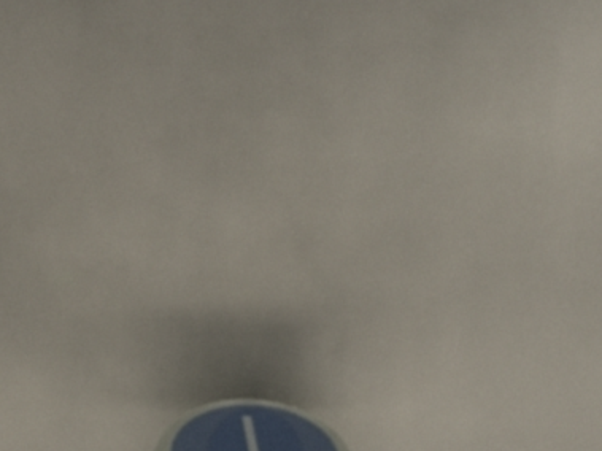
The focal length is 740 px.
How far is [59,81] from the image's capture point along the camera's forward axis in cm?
12.4

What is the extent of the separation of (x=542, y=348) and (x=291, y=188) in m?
0.06

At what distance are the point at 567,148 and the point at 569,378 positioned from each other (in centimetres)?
4.7

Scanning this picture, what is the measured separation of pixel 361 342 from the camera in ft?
0.47

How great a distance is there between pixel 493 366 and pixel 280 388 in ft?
0.14

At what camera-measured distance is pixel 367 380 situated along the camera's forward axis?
0.14m

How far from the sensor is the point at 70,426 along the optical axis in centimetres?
14.6

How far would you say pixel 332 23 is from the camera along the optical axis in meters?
0.12

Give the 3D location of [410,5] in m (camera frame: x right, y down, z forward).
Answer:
(0.018, -0.036, 0.121)

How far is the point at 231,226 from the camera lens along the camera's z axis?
0.437 ft

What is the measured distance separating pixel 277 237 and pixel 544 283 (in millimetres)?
51

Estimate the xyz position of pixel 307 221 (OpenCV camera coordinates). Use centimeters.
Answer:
(0.1, -0.1, 13.3)

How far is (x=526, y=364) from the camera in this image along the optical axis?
144 millimetres

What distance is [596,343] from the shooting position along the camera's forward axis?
14.3 cm

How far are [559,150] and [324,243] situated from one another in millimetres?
45

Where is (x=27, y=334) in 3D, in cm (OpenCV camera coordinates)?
(-5.2, 2.1, 13.9)

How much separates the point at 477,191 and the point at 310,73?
3.7 cm

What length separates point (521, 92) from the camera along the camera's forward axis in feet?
0.41

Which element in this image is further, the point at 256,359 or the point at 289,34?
the point at 256,359
